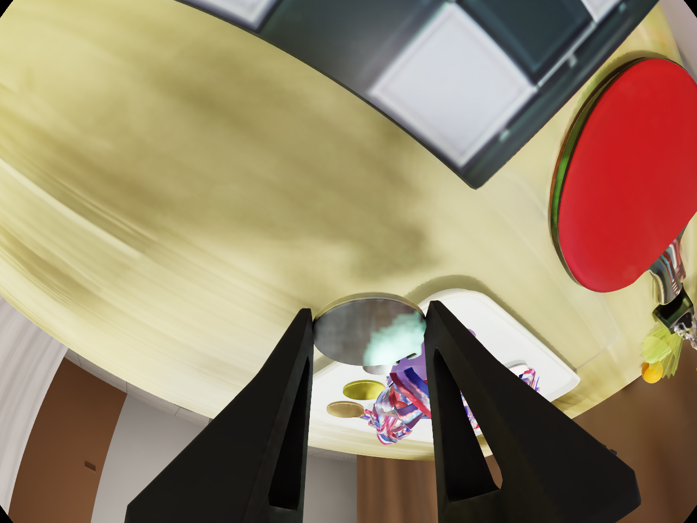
Comparing point (564,159) with the yellow shuttlecock at (656,351), the nearer to the camera is point (564,159).
For the red table tennis paddle at (643,142) versus the bronze medal at (352,406), closer to the camera is the red table tennis paddle.
From the look of it, point (493,484) is 0.062 m from the camera.
When point (583,226) and point (535,352) are compared by distance to the camera, the closer is point (583,226).
